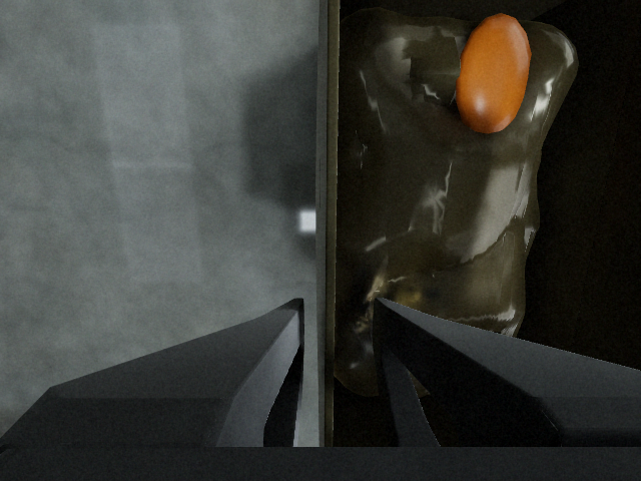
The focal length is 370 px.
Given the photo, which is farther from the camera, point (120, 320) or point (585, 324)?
point (120, 320)

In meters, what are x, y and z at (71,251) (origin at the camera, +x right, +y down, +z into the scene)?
(-0.166, 0.007, 0.245)

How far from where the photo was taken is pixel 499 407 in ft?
0.125

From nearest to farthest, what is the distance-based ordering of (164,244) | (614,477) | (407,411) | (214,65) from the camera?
(614,477) → (407,411) → (214,65) → (164,244)

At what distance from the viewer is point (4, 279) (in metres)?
0.250

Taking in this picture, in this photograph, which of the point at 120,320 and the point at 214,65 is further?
the point at 120,320

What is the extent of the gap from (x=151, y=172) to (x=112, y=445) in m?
0.231

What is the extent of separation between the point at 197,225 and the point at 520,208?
0.187 metres

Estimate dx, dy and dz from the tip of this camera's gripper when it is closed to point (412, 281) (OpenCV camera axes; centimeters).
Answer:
(3.2, -0.6, 4.2)

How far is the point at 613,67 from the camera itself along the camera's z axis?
4.67 inches

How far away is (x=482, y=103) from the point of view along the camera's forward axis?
125mm

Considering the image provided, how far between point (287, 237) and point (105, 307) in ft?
0.451

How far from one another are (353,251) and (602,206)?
85mm

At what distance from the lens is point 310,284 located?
25.4 cm

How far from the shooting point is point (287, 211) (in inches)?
9.45

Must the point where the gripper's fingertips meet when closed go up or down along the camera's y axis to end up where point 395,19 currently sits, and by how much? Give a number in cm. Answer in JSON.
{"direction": "up", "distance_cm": 10.1}

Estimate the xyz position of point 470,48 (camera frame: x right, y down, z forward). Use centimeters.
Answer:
(5.0, -6.3, 12.2)

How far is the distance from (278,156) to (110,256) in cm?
13.2

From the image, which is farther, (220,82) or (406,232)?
(220,82)

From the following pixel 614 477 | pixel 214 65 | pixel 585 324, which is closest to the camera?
pixel 614 477

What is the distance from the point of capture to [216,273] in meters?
0.251

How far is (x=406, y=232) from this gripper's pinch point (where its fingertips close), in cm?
4.6

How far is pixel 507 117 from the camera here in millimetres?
127

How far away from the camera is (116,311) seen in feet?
0.845

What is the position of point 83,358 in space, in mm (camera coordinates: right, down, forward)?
(-172, 86, 267)

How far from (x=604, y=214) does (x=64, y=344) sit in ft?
1.060

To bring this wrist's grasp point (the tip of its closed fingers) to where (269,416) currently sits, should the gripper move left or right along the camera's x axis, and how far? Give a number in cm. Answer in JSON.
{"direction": "left", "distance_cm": 1.7}
